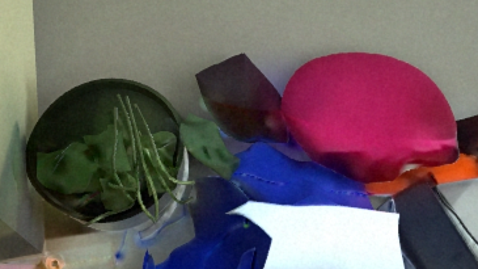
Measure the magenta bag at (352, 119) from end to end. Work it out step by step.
Physical size: about 25.0 cm
Edge pixels: (292, 134), (445, 96)
Size in the image = sqrt((445 - 292)^2 + (134 - 96)^2) = 158 px
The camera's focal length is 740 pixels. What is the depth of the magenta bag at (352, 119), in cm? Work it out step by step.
Depth = focal length * physical size / size in the image = 740 * 25.0 / 158 = 117.1 cm
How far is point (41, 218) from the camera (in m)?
1.065
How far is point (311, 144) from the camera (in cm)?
110.1
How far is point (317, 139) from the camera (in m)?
1.101
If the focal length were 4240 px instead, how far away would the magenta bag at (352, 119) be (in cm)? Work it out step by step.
Depth = focal length * physical size / size in the image = 4240 * 25.0 / 158 = 670.9 cm
